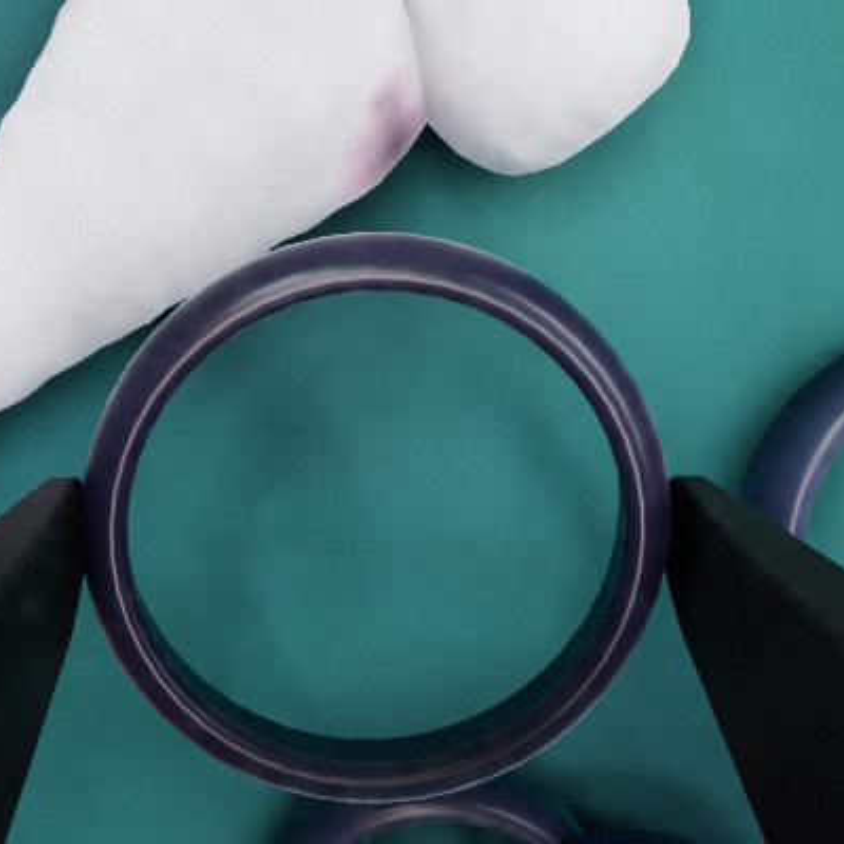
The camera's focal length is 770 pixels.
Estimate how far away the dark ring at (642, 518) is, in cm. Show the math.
Physical size ≈ 7.6 cm
Opposite edges: (169, 723), (580, 312)
Apparent size = √((580 − 169)² + (723 − 312)²) = 581 px
Depth = focal length × physical size ÷ apparent size = 770 × 7.6 ÷ 581 = 10.1 cm
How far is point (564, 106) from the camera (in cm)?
11.2
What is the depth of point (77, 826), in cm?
17.3
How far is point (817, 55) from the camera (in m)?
0.143
